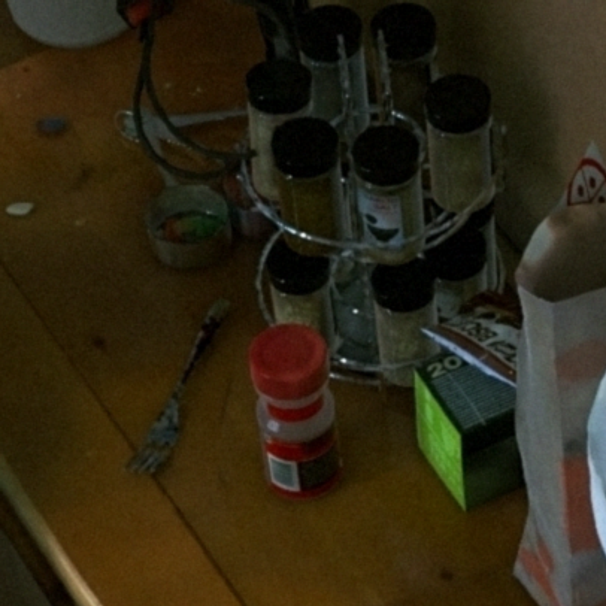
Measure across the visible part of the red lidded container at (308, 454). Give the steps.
Physical span ~ 5.2 cm
Edge pixels: (261, 445), (337, 434)
Span in pixels = sqrt((337 - 261)**2 + (445 - 434)**2) = 77 px
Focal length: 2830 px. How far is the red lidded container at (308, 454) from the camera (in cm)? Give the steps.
Distance from the camera = focal length * physical span / span in pixels = 2830 * 5.2 / 77 = 191.1 cm
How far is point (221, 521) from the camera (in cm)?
194.8
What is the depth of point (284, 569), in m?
1.92
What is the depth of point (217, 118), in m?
2.14
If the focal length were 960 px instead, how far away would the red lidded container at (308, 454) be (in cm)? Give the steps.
Distance from the camera = focal length * physical span / span in pixels = 960 * 5.2 / 77 = 64.8 cm
